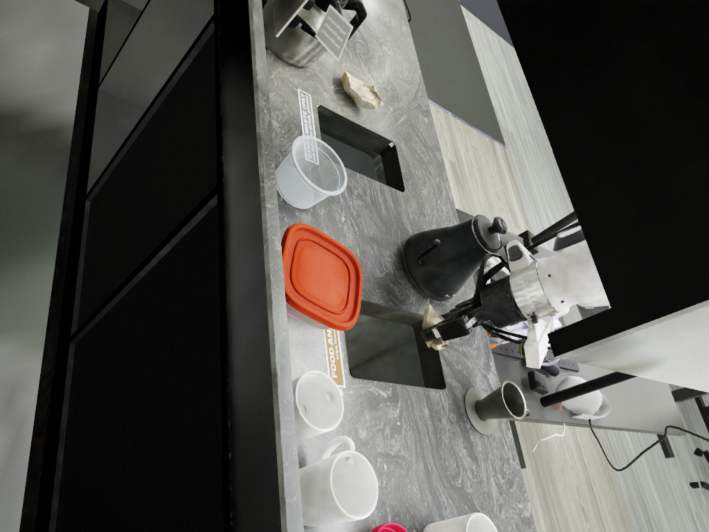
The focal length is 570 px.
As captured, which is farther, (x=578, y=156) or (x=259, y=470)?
(x=259, y=470)

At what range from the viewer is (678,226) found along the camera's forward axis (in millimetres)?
363

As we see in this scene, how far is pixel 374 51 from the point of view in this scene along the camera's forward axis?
1.450 meters

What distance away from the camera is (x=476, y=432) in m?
1.049

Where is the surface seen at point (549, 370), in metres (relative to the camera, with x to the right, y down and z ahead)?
(0.531, 0.284, 1.545)

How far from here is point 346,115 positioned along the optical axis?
122.9 cm

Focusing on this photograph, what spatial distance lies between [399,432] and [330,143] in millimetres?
826

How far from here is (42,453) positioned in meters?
1.335

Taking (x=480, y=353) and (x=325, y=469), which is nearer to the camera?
(x=325, y=469)

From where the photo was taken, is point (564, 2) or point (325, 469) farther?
point (325, 469)

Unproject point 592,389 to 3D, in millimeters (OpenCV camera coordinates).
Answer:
(583, 303, 1390)

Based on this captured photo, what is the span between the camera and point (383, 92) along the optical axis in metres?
1.386

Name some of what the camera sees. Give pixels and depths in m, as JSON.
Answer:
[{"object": "flared metallic container", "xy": [509, 405], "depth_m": 1.069}, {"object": "clear plastic tub", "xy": [302, 167], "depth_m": 1.033}, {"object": "beige crumpled paper", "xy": [352, 85], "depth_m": 1.232}, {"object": "white mug", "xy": [340, 493], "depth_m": 0.754}, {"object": "black kettle lid", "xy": [486, 235], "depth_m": 1.049}]

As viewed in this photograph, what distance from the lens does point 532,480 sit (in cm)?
257.1

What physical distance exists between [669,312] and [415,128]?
3.695 ft

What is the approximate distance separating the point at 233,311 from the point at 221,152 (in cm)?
29.2

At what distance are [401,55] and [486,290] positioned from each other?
2.924 ft

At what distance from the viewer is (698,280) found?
34.7 cm
